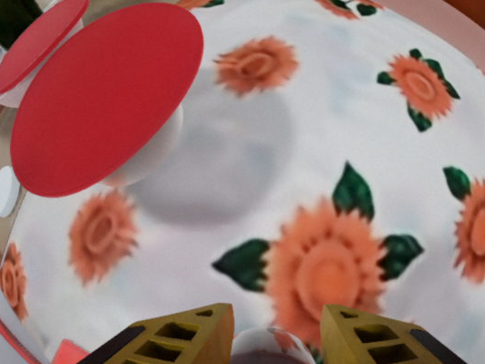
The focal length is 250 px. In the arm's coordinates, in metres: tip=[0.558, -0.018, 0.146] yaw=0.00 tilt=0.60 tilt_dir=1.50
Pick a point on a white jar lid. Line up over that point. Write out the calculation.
White jar lid: at (0, 198)
Where the gripper would land: (273, 294)
Error right in the image ~ -0.289 m
Error up in the image ~ 0.063 m
Image right, in the arm's axes = (cos(yaw), sin(yaw)) = (cos(0.00), sin(0.00)) = (1.000, 0.000)
Image up, in the arm's axes = (-sin(yaw), cos(yaw)) = (0.000, 1.000)
Move = error right * image right + error up * image up = -0.289 * (1.000, 0.000) + 0.063 * (0.000, 1.000) = (-0.289, 0.063) m
New position = tip + move = (0.558, -0.018) + (-0.289, 0.063) = (0.269, 0.045) m
Length of the move = sqrt((-0.289)**2 + 0.063**2) = 0.296 m
Lined up before the move (within 0.02 m)? 0.296 >= 0.02, so no
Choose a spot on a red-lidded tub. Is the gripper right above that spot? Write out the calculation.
Red-lidded tub: at (71, 8)
Where the gripper would land: (273, 294)
Error right in the image ~ -0.184 m
Error up in the image ~ 0.224 m
Image right, in the arm's axes = (cos(yaw), sin(yaw)) = (cos(0.00), sin(0.00)) = (1.000, 0.000)
Image up, in the arm's axes = (-sin(yaw), cos(yaw)) = (0.000, 1.000)
Move = error right * image right + error up * image up = -0.184 * (1.000, 0.000) + 0.224 * (0.000, 1.000) = (-0.184, 0.224) m
New position = tip + move = (0.558, -0.018) + (-0.184, 0.224) = (0.374, 0.206) m
Length of the move = sqrt((-0.184)**2 + 0.224**2) = 0.290 m
Lined up (within 0.02 m)? 0.290 >= 0.02, so no
